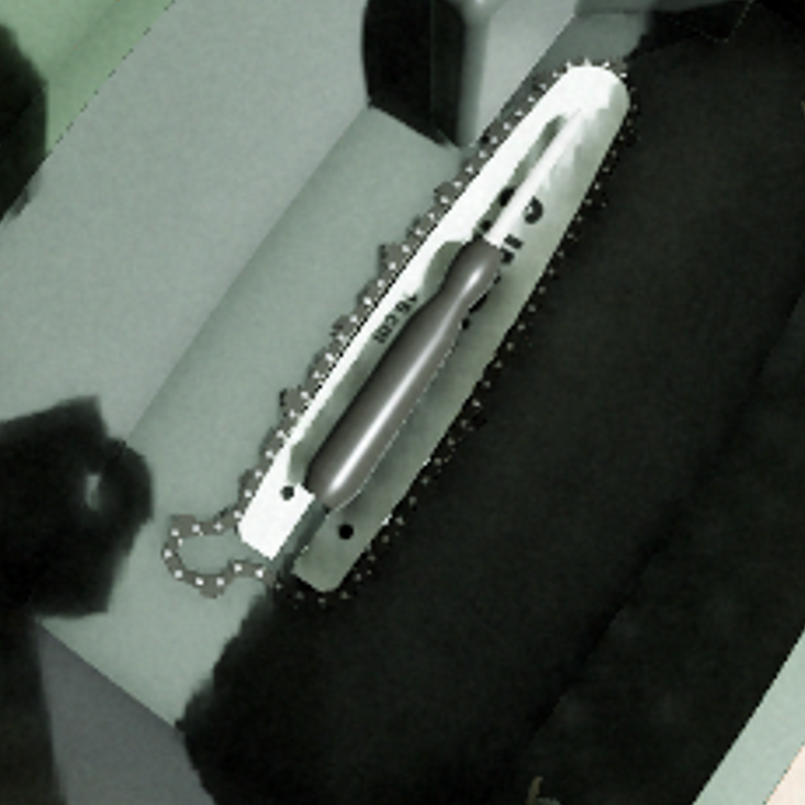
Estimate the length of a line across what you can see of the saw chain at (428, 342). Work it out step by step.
Actual size: about 4.6 cm
Edge pixels: (366, 294), (491, 391)
Size in pixels = sqrt((491 - 366)^2 + (391 - 294)^2) = 158 px
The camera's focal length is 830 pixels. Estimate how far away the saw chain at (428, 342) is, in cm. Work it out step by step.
Depth = focal length * actual size / size in pixels = 830 * 4.6 / 158 = 24.2 cm
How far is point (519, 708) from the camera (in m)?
0.229
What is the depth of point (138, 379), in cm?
22.5
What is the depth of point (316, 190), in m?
0.245
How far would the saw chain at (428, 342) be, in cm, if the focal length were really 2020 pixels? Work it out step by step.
Depth = focal length * actual size / size in pixels = 2020 * 4.6 / 158 = 58.8 cm
